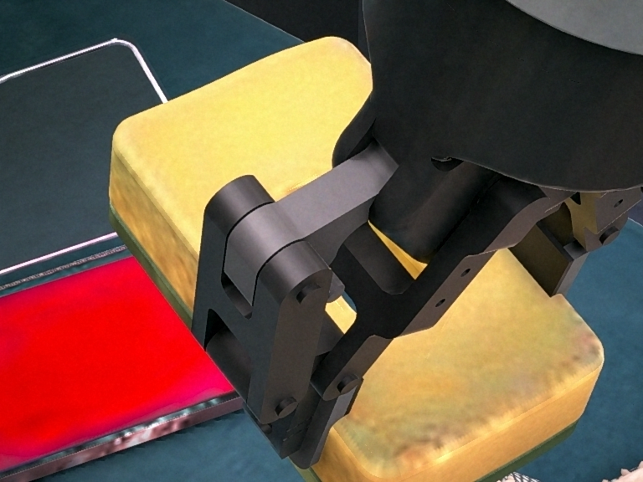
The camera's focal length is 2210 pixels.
1. From the camera, how far is the surface at 320,163? Report lengths in mm. Just the number.
516
2. Need the camera-distance difference: the surface at 41,14 minus the surface at 281,74. Report lengths in mm. Just the number.
344
3. Pick the farther one: the surface at 511,453 or the surface at 304,354.
surface at 511,453
4. How far away from the viewer does the surface at 445,413 sit? Report lengths in mm. Just the number.
485
5. What's the depth of the surface at 431,355 in this frame? Report lengths in mm. Just the number.
493
6. Using depth, how far is the surface at 320,163 from the surface at 511,453? Report lengths in mm. Just the number.
81
